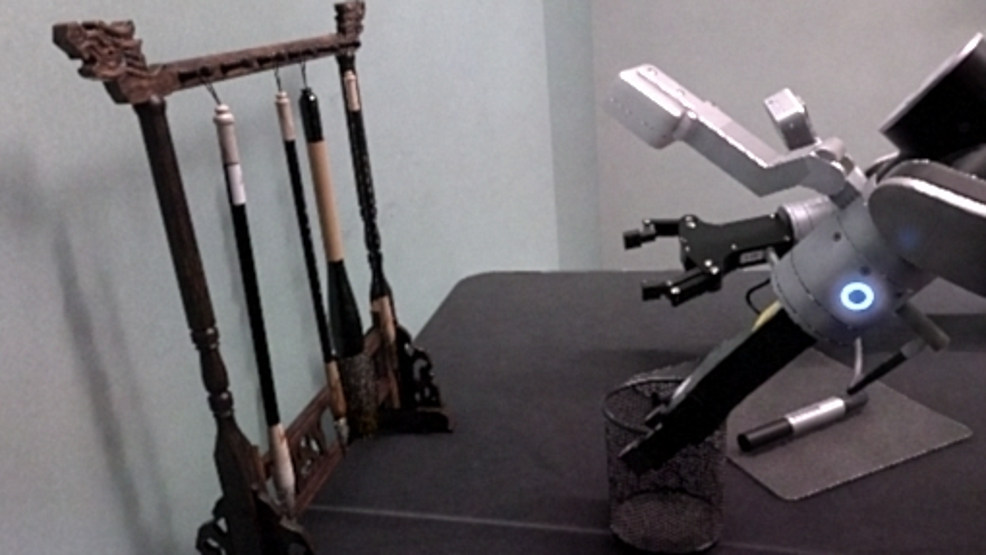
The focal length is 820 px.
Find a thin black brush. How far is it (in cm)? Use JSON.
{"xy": [310, 262], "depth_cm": 53.8}
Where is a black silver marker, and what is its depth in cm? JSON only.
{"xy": [814, 412], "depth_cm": 68.6}
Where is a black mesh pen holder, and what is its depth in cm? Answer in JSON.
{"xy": [658, 540], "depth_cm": 56.6}
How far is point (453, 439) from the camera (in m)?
0.725
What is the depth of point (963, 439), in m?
0.668
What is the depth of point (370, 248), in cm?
68.2
